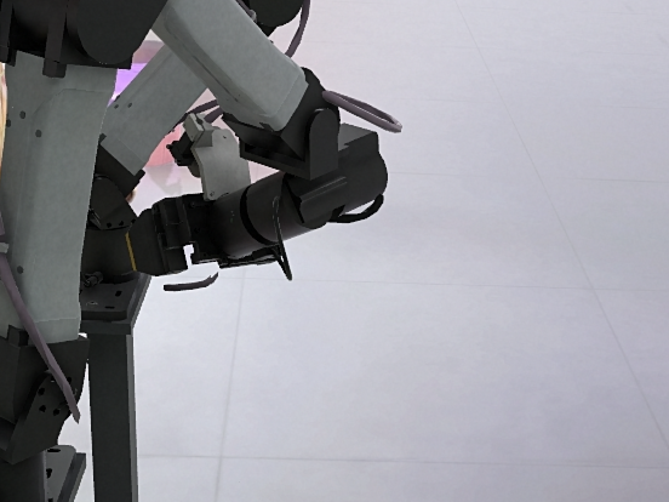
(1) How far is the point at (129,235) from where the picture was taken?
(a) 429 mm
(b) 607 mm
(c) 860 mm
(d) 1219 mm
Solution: (d)
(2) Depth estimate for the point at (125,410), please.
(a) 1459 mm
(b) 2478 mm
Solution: (a)
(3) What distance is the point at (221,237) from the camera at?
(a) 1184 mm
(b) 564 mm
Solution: (a)
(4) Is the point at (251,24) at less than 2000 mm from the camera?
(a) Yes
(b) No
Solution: (a)
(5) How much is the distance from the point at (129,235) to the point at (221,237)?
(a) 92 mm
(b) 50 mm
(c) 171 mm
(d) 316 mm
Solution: (a)
